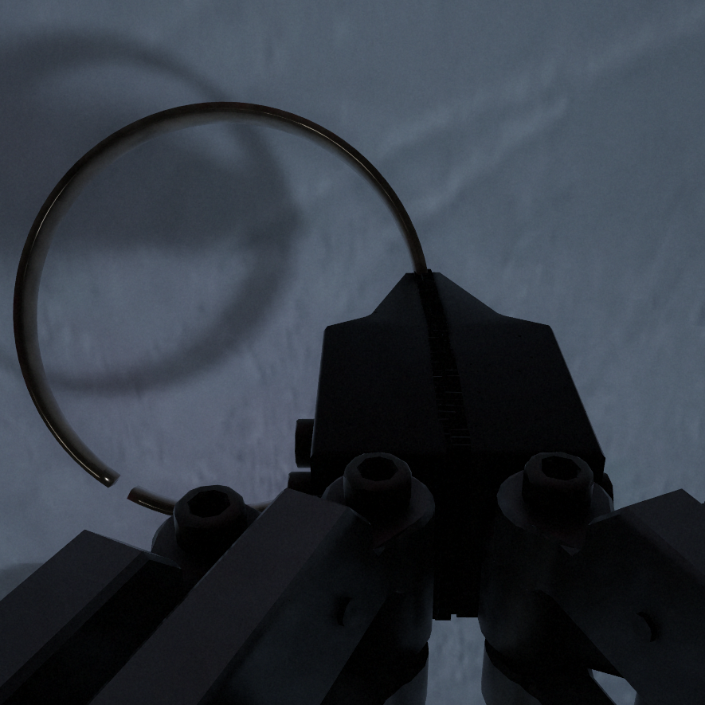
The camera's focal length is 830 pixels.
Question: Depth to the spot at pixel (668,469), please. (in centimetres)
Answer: 15.8 cm

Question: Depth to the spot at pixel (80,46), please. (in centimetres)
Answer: 15.8 cm

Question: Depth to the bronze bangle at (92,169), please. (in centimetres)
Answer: 12.8 cm

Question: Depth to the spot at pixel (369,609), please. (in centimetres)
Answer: 6.1 cm

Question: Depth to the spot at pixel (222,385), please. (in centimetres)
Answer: 15.8 cm

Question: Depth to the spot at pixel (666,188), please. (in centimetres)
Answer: 15.3 cm

